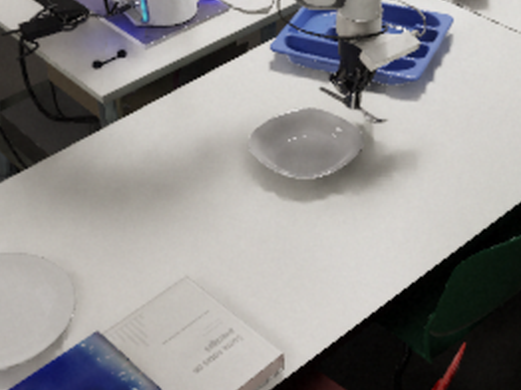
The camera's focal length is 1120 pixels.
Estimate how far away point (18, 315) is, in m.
1.903
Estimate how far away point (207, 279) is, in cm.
195.6
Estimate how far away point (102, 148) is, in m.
2.291
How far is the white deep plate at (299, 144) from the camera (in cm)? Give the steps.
Actual span ≈ 22.6 cm
Edge pixels: (249, 143), (363, 143)
Span in pixels = 363 - 249 = 114 px
Depth = focal length * actual span / span in pixels = 1120 * 22.6 / 114 = 222.0 cm
